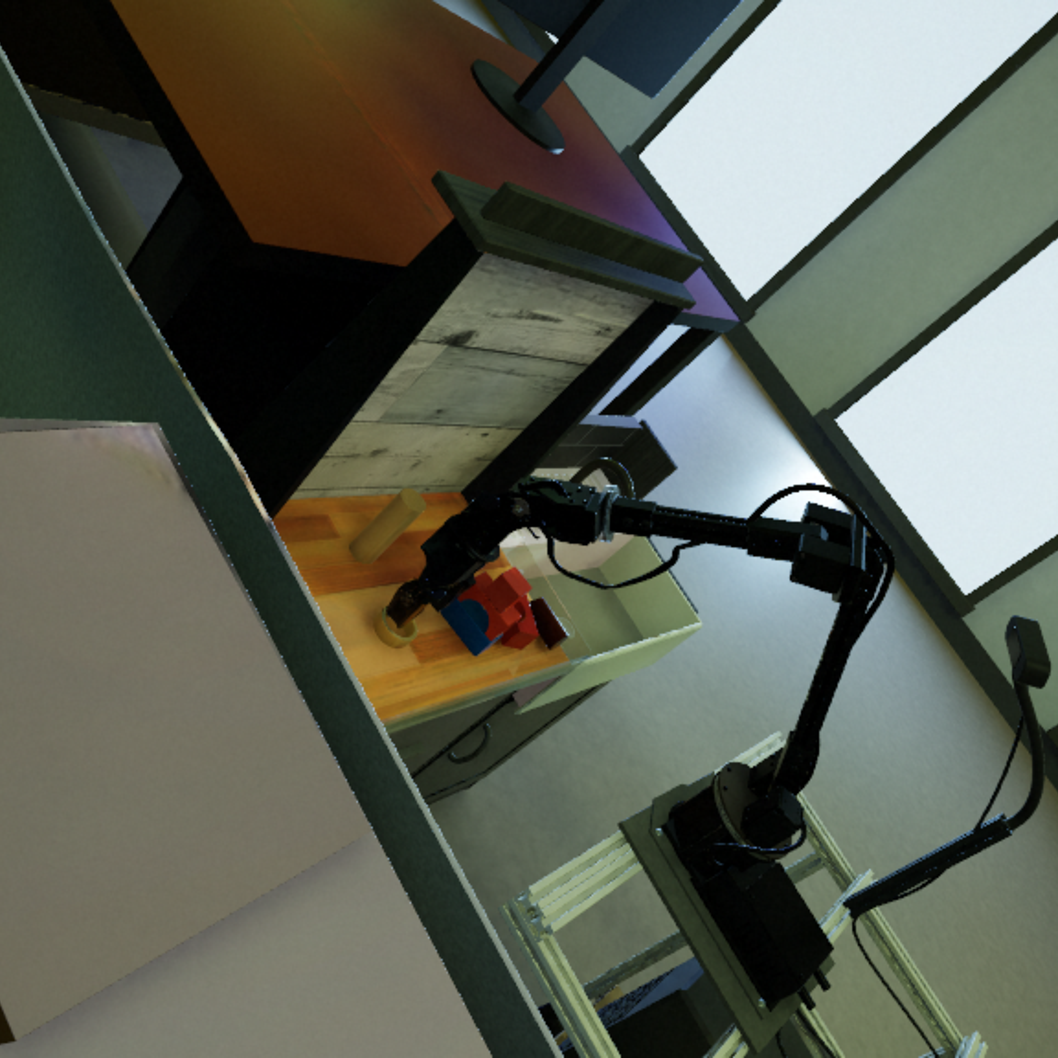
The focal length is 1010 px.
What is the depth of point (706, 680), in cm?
249.3
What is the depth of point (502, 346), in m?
0.961
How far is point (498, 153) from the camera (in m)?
1.503
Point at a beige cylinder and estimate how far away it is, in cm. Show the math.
Position in the image: (384, 531)
Endpoints: (355, 558), (419, 494)
Size in pixels = sqrt((419 - 355)**2 + (558 - 494)**2) = 91 px
True size ~ 9.3 cm
Distance from the camera = focal length * true size / size in pixels = 1010 * 9.3 / 91 = 103.2 cm
